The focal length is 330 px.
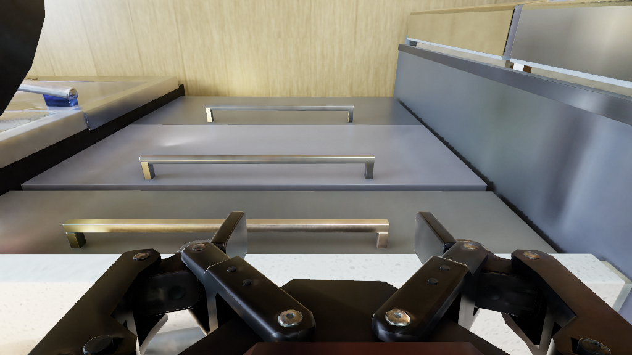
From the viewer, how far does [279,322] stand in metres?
0.08

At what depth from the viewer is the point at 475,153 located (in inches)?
21.12

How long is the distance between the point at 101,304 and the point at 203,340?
3.2 centimetres

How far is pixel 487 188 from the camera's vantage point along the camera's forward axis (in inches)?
19.63

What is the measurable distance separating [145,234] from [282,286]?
0.32 meters

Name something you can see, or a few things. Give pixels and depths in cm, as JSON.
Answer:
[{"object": "counter drawer", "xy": [314, 114], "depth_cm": 82.7}, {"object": "flat panel", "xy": [36, 129], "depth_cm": 50.9}]

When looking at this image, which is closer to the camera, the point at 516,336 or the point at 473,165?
the point at 516,336

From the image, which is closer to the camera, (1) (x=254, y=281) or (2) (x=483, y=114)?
(1) (x=254, y=281)

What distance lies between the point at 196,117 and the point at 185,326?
60.5 centimetres

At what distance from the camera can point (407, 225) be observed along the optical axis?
37.9cm

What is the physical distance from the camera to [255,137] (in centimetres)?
65.6

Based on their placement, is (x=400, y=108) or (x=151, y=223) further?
(x=400, y=108)

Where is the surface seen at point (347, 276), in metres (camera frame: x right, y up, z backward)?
(0.026, -0.081, -0.271)

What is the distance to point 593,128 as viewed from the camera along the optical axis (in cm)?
31.2

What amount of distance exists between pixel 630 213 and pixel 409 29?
2.672 feet

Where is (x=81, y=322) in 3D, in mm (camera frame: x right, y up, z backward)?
(-59, -36, -83)

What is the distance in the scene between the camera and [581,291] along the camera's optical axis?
94 millimetres

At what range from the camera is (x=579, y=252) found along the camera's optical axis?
32.6 cm
